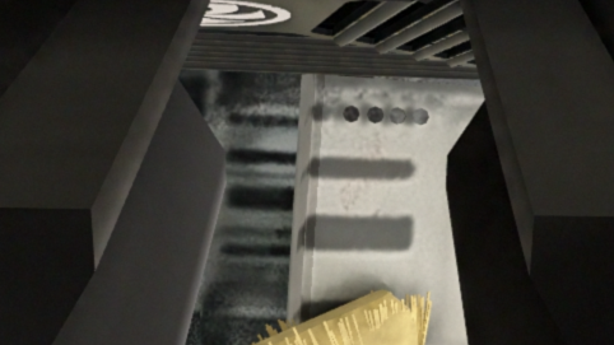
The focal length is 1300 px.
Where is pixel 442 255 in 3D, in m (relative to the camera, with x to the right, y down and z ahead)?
(0.030, 0.018, 0.283)

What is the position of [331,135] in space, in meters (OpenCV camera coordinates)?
(0.005, -0.008, 0.278)

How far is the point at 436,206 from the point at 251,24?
0.406ft

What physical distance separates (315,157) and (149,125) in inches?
8.11

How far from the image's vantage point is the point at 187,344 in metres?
0.426

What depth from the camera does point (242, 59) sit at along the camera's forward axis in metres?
0.208

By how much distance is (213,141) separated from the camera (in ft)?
0.366

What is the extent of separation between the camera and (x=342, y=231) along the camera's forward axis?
0.917ft

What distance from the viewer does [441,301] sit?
0.284 m

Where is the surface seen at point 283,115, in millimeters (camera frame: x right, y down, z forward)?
(-8, -19, 430)

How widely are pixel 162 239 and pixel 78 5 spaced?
1.7 centimetres

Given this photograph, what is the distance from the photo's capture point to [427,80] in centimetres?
43.7

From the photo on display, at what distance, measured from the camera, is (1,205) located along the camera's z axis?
5.7cm

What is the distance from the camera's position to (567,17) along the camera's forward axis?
86mm

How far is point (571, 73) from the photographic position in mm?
75
